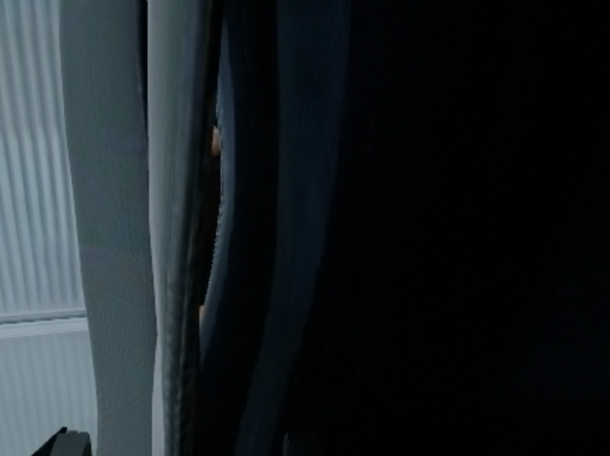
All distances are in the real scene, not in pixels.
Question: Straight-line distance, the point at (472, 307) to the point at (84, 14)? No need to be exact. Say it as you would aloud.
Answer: Fifteen centimetres

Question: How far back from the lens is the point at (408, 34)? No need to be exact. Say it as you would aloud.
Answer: Ten centimetres

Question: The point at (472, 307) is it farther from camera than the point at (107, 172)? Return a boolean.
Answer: False

